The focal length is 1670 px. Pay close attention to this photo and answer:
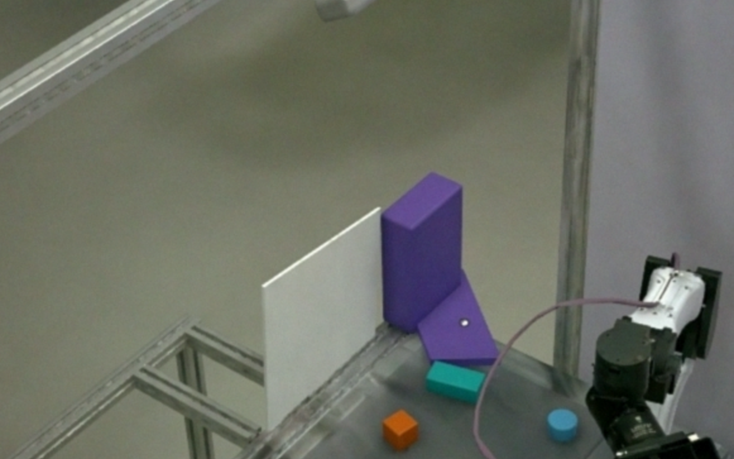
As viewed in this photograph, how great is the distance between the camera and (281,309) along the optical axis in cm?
228.7

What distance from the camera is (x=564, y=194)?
2.283 metres

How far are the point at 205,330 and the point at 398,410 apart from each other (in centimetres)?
34.4

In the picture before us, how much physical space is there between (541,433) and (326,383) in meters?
0.328

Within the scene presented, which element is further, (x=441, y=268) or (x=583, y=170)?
(x=441, y=268)

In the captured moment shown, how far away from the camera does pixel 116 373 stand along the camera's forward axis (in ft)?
8.161

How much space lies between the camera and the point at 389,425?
2.334 m

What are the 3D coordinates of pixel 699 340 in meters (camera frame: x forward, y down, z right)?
(2.021, 0.134, 0.402)

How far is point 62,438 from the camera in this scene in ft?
7.922

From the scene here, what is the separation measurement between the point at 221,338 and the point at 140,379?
142 millimetres

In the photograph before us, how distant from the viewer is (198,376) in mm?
2640

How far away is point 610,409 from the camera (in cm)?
174.3

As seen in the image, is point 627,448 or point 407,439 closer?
point 627,448

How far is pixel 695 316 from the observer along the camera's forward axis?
1994 mm

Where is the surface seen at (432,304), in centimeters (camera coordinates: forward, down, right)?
(253.7, 11.3, 10.0)

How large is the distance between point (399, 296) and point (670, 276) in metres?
0.602

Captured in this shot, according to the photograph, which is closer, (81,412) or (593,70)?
(593,70)
